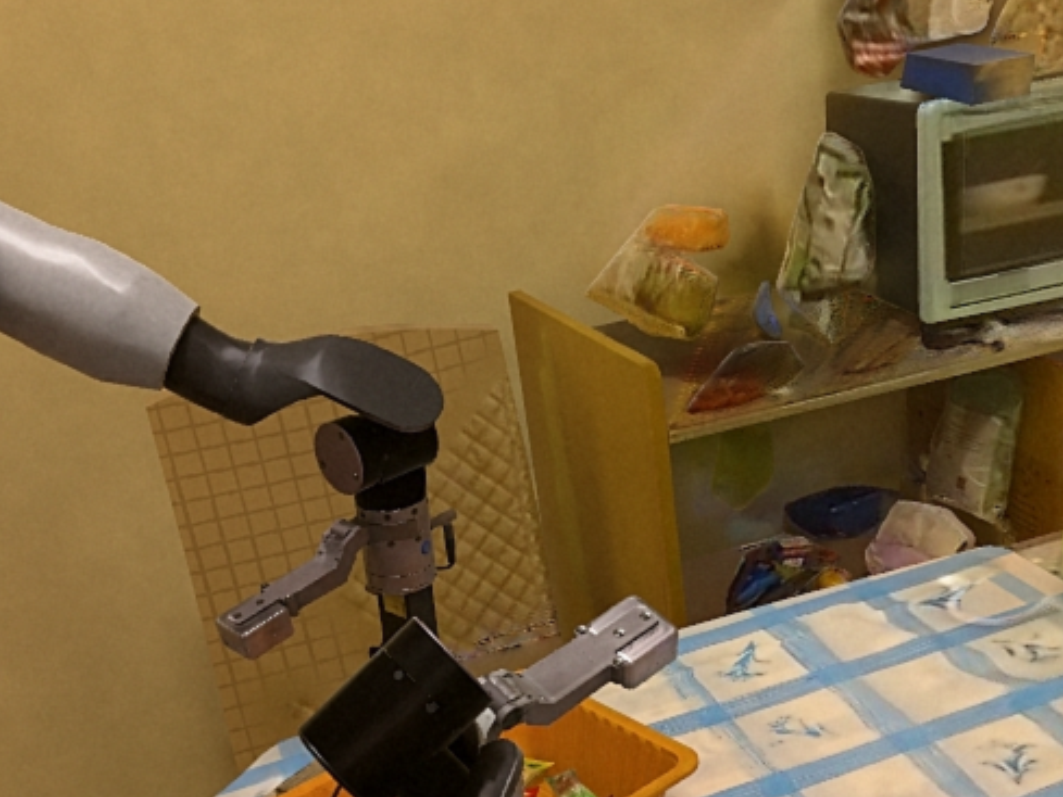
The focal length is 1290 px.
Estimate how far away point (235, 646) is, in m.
0.944
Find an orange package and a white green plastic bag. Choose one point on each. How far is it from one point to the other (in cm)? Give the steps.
Orange package: at (694, 237), depth ~ 178.1 cm
White green plastic bag: at (824, 252), depth ~ 183.6 cm
Difference across the image ~ 18.9 cm
Depth difference = 183.6 - 178.1 = 5.5 cm
Straight-line distance = sqrt(difference across the image**2 + depth difference**2) = sqrt(18.9**2 + 5.5**2) = 19.7 cm
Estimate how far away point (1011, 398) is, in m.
1.845
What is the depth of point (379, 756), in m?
0.603
